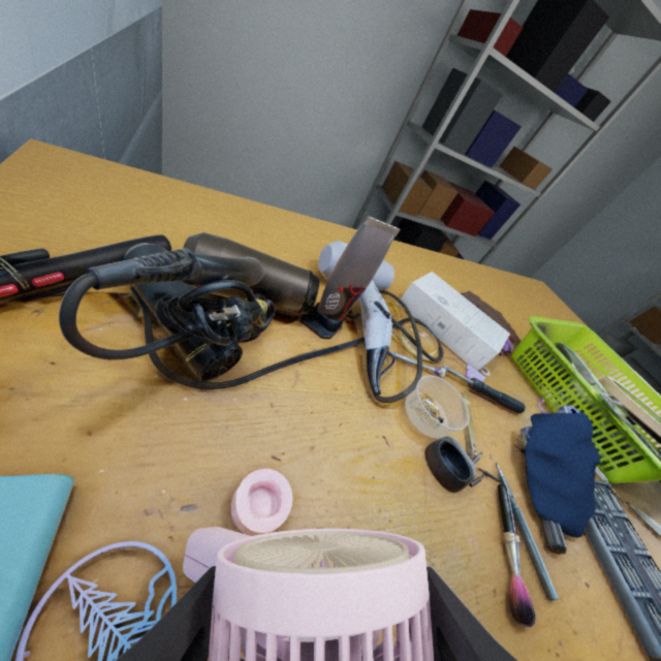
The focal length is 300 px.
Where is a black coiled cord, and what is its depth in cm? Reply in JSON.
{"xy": [242, 325], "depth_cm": 22.4}
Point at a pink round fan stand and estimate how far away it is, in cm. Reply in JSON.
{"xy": [260, 507], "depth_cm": 22.6}
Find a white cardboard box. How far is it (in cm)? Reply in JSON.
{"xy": [486, 337], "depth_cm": 44.7}
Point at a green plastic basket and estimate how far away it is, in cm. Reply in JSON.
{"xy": [583, 337], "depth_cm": 56.2}
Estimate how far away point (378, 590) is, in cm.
7.7
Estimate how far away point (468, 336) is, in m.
0.45
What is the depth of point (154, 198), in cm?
43.7
